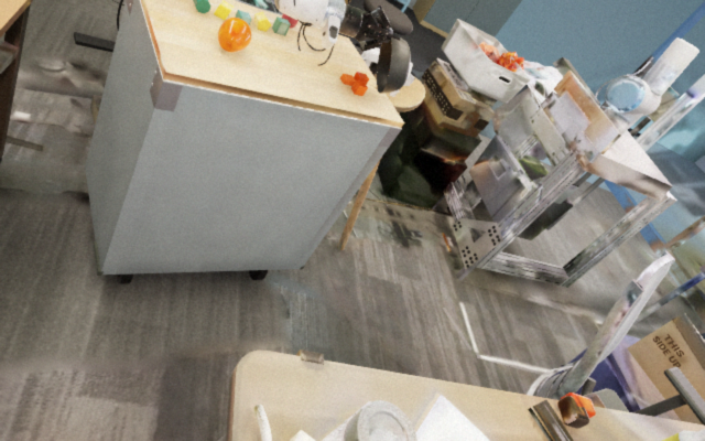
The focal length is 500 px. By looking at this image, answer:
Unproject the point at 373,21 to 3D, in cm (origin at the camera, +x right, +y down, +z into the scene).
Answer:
(5.8, -53.8, 136.0)

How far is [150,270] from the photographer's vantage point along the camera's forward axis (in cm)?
158.2

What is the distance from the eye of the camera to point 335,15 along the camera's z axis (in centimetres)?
130.8

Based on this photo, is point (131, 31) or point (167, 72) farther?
point (131, 31)

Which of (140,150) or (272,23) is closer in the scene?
(140,150)

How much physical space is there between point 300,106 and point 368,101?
26.5cm

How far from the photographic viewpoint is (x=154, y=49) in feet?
3.750

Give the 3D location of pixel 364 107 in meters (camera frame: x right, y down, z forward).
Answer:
(0.033, -0.324, 1.442)

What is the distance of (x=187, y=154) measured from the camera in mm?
1273

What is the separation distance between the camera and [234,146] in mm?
1310

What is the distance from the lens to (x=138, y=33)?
1.256 metres

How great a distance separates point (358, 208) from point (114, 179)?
1.111 m

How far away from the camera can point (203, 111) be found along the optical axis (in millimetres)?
1188

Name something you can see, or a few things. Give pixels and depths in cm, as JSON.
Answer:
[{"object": "black bowl", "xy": [397, 51], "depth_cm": 138.7}]

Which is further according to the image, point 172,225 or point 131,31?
point 172,225

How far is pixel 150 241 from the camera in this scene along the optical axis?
4.843 feet

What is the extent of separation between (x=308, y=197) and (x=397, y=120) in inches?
14.58

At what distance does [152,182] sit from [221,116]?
10.43 inches
